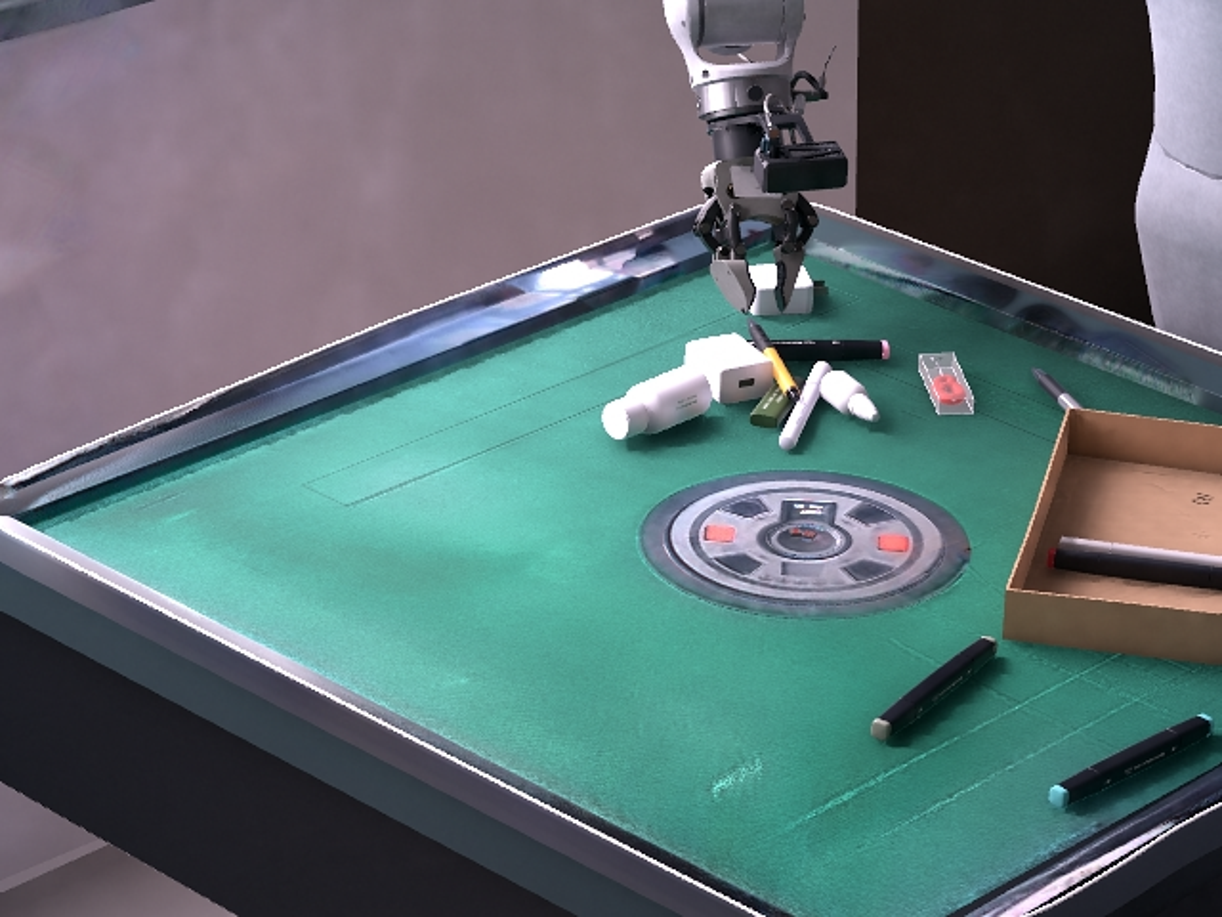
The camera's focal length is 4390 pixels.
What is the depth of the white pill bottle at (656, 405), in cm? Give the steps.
Physical span: about 3.8 cm
Opposite edges: (647, 381), (666, 427)
Span in the image = sqrt((666 - 647)^2 + (427 - 381)^2) = 50 px
Depth = focal length * physical span / span in the image = 4390 * 3.8 / 50 = 333.6 cm
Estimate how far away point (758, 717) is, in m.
2.967
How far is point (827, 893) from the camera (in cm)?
276.1
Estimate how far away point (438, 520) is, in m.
3.229
